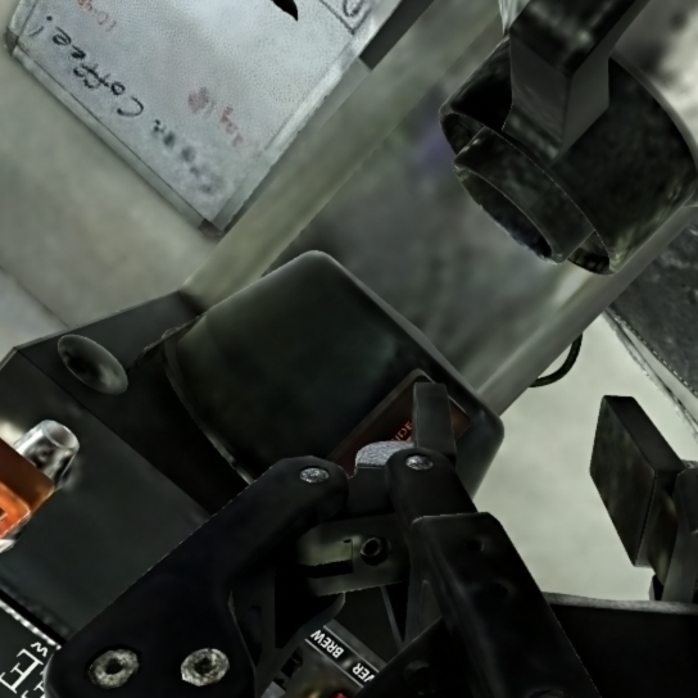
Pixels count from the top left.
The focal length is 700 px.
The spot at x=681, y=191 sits 25.9 cm from the camera.
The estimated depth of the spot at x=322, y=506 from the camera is 11.1 cm.
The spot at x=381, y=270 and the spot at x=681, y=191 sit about 19.4 cm from each other.
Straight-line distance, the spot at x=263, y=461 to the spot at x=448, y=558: 16.8 cm.
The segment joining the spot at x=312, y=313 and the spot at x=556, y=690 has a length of 20.7 cm.
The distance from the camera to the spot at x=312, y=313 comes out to 26.9 cm.
